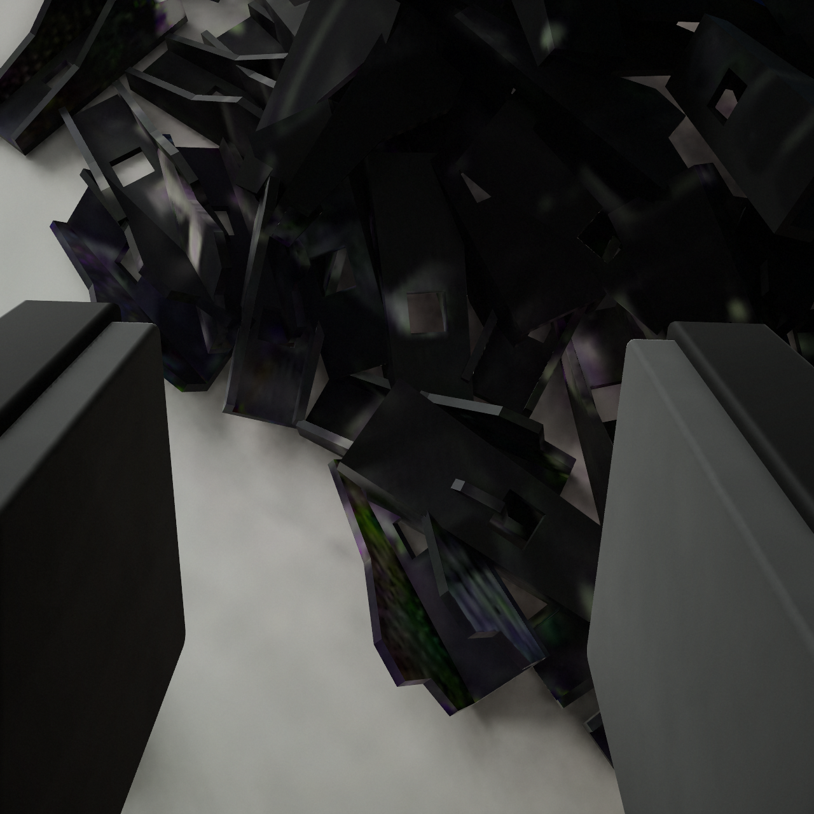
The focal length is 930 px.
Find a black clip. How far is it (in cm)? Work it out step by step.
Pixel: (416, 262)
Edge pixels: (379, 281), (465, 271)
Size in the image = sqrt((465 - 379)**2 + (281 - 271)**2) = 87 px
True size ~ 1.6 cm
Distance from the camera = focal length * true size / size in the image = 930 * 1.6 / 87 = 17.1 cm
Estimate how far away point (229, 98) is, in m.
0.173
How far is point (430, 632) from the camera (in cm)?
14.9
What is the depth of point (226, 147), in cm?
18.2
